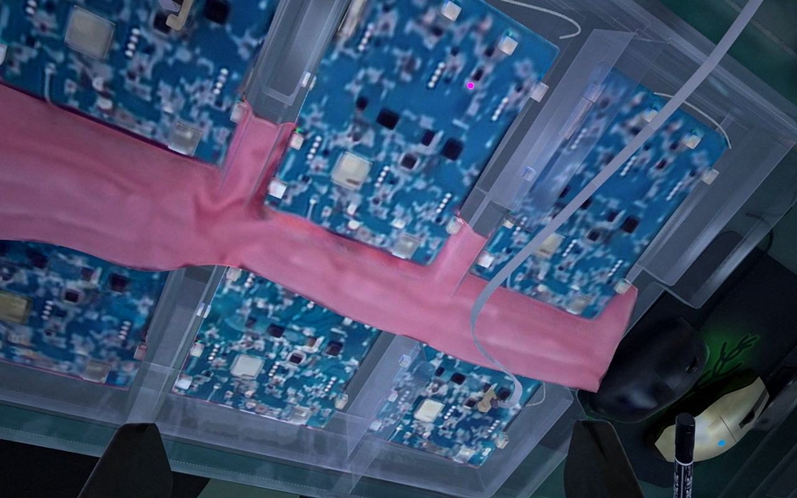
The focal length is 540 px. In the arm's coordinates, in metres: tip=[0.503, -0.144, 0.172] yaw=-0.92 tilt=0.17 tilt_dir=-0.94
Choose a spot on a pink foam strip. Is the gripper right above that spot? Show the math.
Pink foam strip: pixel (105, 186)
Spot straight below the gripper: (325, 143)
Offset right in the picture ≈ -0.110 m
Offset up in the picture ≈ -0.012 m
Picture right, in the arm's axes = (cos(yaw), sin(yaw)) = (cos(-0.92), sin(-0.92)) = (0.606, -0.796)
Picture up, in the arm's axes = (-sin(yaw), cos(yaw)) = (0.796, 0.606)
Move = offset right × picture right + offset up × picture up = -0.110 × (0.606, -0.796) + (-0.012) × (0.796, 0.606) = (-0.076, 0.080) m
New position = tip + move = (0.503, -0.144) + (-0.076, 0.080) = (0.427, -0.064) m
Distance to move = √((-0.076)² + 0.080²) = 0.110 m
Lined up (within 0.02 m)? 0.110 ≥ 0.02, so no
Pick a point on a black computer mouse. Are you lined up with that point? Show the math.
Black computer mouse: pixel (653, 360)
Spot straight below the gripper: (325, 143)
Offset right in the picture ≈ 0.259 m
Offset up in the picture ≈ -0.209 m
Picture right, in the arm's axes = (cos(yaw), sin(yaw)) = (cos(-0.92), sin(-0.92)) = (0.606, -0.796)
Picture up, in the arm's axes = (-sin(yaw), cos(yaw)) = (0.796, 0.606)
Move = offset right × picture right + offset up × picture up = 0.259 × (0.606, -0.796) + (-0.209) × (0.796, 0.606) = (-0.009, -0.333) m
New position = tip + move = (0.503, -0.144) + (-0.009, -0.333) = (0.494, -0.477) m
Distance to move = √((-0.009)² + (-0.333)²) = 0.333 m
Lined up (within 0.02 m)? 0.333 ≥ 0.02, so no
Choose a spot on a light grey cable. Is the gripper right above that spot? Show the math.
Light grey cable: pixel (710, 61)
Spot straight below the gripper: (325, 143)
Offset right in the picture ≈ 0.179 m
Offset up in the picture ≈ 0.045 m
Picture right, in the arm's axes = (cos(yaw), sin(yaw)) = (cos(-0.92), sin(-0.92)) = (0.606, -0.796)
Picture up, in the arm's axes = (-sin(yaw), cos(yaw)) = (0.796, 0.606)
Move = offset right × picture right + offset up × picture up = 0.179 × (0.606, -0.796) + 0.045 × (0.796, 0.606) = (0.144, -0.115) m
New position = tip + move = (0.503, -0.144) + (0.144, -0.115) = (0.647, -0.259) m
Distance to move = √(0.144² + (-0.115)²) = 0.184 m
Lined up (within 0.02 m)? 0.184 ≥ 0.02, so no
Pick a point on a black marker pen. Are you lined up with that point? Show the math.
Black marker pen: pixel (682, 472)
Spot straight below the gripper: (325, 143)
Offset right in the picture ≈ 0.196 m
Offset up in the picture ≈ -0.185 m
Picture right, in the arm's axes = (cos(yaw), sin(yaw)) = (cos(-0.92), sin(-0.92)) = (0.606, -0.796)
Picture up, in the arm's axes = (-sin(yaw), cos(yaw)) = (0.796, 0.606)
Move = offset right × picture right + offset up × picture up = 0.196 × (0.606, -0.796) + (-0.185) × (0.796, 0.606) = (-0.028, -0.268) m
New position = tip + move = (0.503, -0.144) + (-0.028, -0.268) = (0.475, -0.412) m
Distance to move = √((-0.028)² + (-0.268)²) = 0.269 m
Lined up (within 0.02 m)? 0.269 ≥ 0.02, so no
